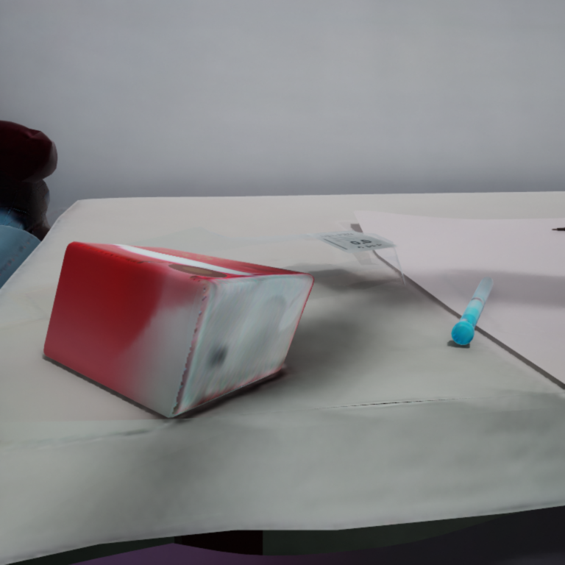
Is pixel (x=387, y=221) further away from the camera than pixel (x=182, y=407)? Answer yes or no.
yes
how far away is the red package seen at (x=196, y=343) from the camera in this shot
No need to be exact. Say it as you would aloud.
thirty-two centimetres
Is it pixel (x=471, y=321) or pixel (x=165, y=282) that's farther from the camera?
pixel (x=471, y=321)
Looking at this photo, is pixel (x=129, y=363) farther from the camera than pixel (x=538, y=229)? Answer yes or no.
no
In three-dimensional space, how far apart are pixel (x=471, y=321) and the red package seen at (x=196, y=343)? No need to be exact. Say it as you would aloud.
twenty centimetres
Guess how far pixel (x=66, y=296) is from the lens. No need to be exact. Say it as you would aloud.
thirty-nine centimetres
